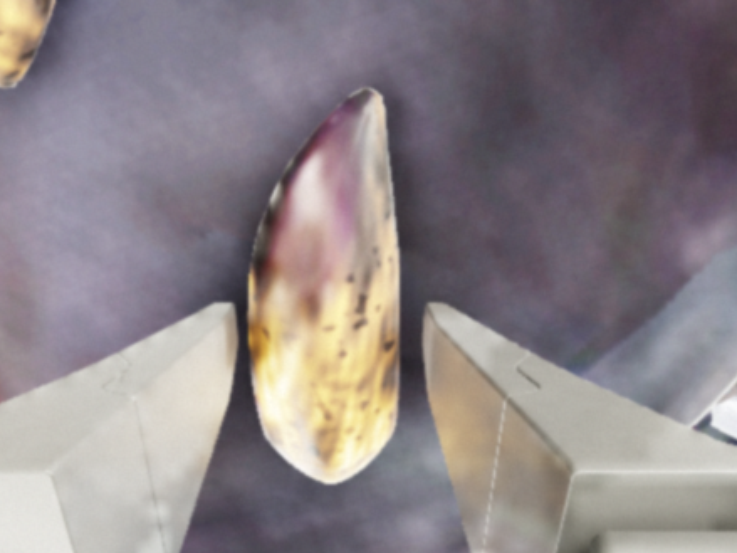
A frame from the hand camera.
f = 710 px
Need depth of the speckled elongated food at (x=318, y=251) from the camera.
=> Its depth is about 12.4 cm.
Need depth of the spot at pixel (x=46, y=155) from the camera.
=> Its depth is about 13.7 cm.
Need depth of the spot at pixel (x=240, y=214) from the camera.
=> Its depth is about 14.6 cm.
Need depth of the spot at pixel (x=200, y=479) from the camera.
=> Its depth is about 12.4 cm.
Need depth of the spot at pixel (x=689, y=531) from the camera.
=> Its depth is about 7.9 cm.
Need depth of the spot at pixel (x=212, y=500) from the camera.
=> Its depth is about 18.8 cm.
